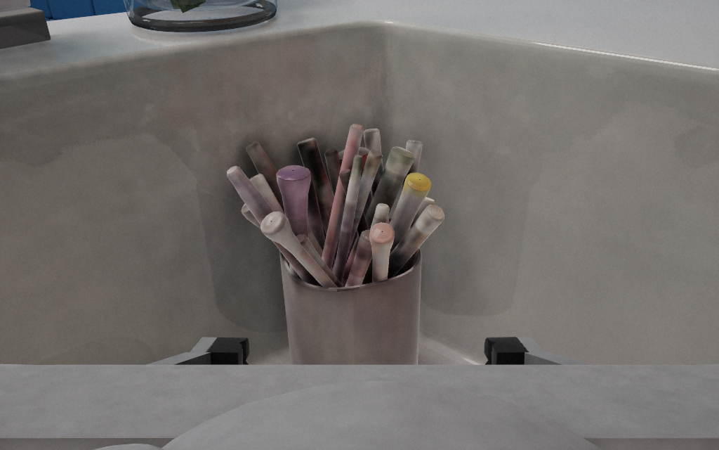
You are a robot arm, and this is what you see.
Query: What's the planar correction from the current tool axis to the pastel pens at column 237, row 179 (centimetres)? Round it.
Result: Slide 5cm to the left and 6cm up.
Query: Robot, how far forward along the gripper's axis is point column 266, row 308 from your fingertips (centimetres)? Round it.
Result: Estimated 15cm.
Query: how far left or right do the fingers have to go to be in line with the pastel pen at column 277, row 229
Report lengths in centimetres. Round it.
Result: I'd say 3cm to the left.
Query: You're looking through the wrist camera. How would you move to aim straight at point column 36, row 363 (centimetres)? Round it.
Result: 15cm to the left and 3cm down should do it.
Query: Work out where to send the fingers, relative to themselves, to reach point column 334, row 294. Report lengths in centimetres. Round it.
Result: The move is 1cm to the left, 0cm up and 7cm forward.
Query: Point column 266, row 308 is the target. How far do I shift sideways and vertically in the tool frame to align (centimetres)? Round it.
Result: To line the gripper up with point column 266, row 308 in its own frame, it should move 6cm to the left and 3cm down.
